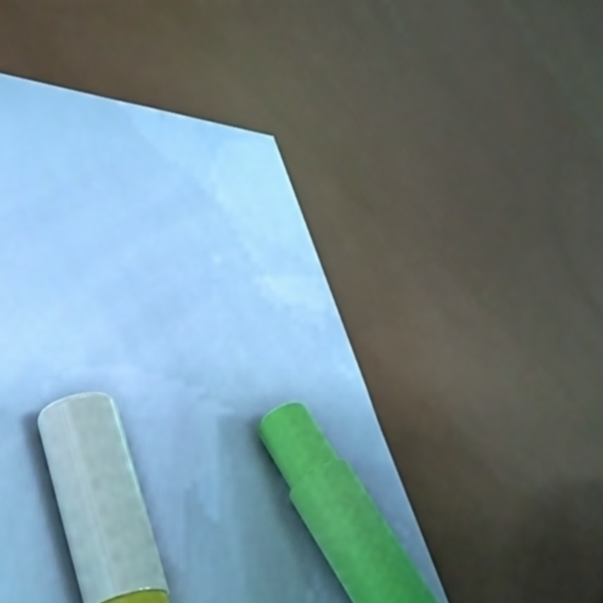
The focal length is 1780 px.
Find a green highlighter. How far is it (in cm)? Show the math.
Location: (325, 477)
Edge pixels: (335, 572), (394, 535)
Apparent size = √((394 − 335)² + (572 − 535)²) = 70 px
True size ≈ 1.4 cm
Distance = focal length × true size / apparent size = 1780 × 1.4 / 70 = 35.6 cm
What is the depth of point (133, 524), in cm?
31.5
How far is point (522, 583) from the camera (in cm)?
42.0
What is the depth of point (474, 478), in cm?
42.9
